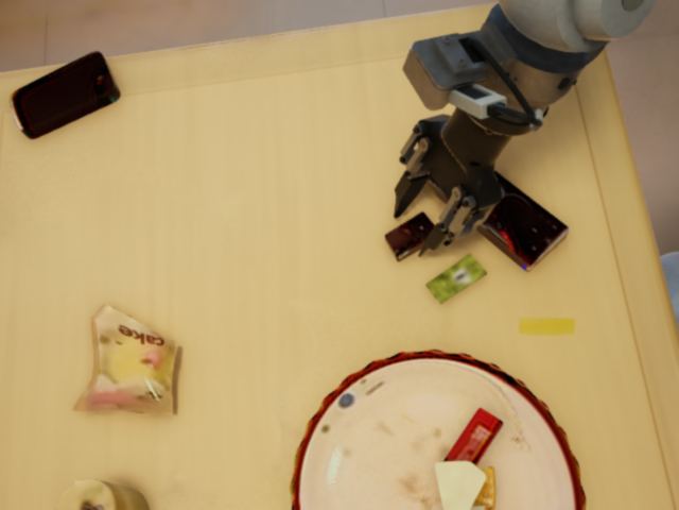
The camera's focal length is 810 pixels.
Pixel x=373, y=368 sits 67.7 cm from the camera.
The range from the camera to pixel x=527, y=496 is 65.3 cm.
Of the black rectangular block near x=72, y=91 and pixel x=354, y=478, the camera is farther from the black rectangular block near x=72, y=91.
In this image, the depth of the pale flat food scrap near x=462, y=474 is roughly 64.8 cm.
In this image, the depth of the wrapped snack near x=132, y=384 is roughly 69.9 cm.
